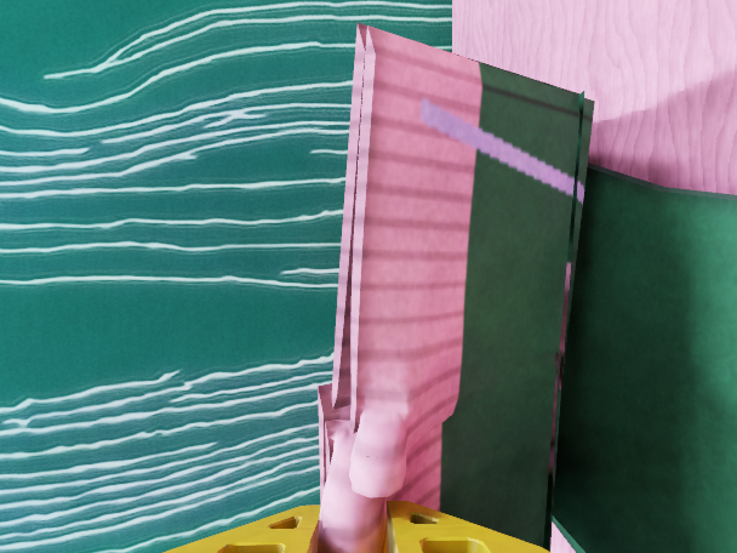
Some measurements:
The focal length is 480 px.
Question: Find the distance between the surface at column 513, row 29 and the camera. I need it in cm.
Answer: 23.3

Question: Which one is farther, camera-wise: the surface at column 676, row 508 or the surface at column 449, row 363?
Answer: surface at column 676, row 508

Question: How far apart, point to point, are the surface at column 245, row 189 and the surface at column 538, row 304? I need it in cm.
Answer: 23.9

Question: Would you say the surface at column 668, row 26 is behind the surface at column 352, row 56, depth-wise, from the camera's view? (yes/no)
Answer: No

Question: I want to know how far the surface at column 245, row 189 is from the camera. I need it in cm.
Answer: 32.7

